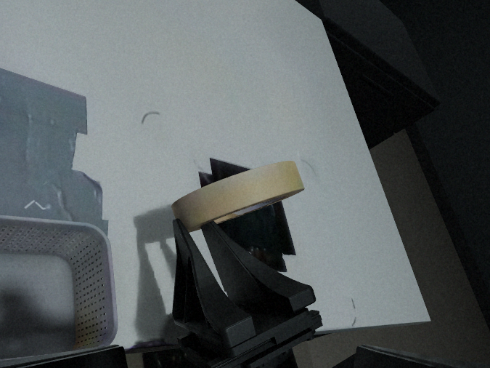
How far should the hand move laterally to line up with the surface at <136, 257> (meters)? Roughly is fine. left 0.11
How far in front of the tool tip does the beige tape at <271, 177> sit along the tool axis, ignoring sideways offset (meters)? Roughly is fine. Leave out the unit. 0.20
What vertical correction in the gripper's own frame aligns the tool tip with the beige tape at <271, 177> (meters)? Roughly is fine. down 0.03
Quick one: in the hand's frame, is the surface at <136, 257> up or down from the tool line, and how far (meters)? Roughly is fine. down 0.13
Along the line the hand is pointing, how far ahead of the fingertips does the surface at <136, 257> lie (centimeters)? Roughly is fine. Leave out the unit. 24
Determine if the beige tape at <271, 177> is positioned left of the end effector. No.
